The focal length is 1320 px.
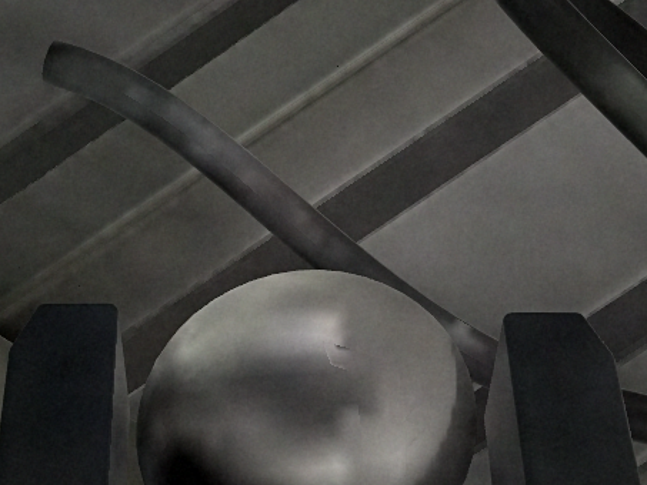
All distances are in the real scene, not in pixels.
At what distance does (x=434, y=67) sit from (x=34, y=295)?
0.059 m

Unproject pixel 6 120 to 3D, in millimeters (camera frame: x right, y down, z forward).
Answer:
(-41, -16, 170)

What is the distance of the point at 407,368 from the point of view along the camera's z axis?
11.5 centimetres

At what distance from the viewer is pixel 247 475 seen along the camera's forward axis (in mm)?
112

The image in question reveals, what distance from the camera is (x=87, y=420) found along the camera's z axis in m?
0.110

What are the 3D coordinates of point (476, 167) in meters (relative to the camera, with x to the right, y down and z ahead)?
(0.019, -0.009, 0.164)

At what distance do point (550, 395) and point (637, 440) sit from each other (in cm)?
3.9

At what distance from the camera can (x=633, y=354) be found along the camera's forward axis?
16.2 cm

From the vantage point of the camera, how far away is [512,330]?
0.390 feet

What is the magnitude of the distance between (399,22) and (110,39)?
37 millimetres

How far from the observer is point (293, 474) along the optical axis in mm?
111

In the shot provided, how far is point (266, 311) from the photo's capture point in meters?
0.117

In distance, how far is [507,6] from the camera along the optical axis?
0.134m

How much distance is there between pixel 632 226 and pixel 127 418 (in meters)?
0.069
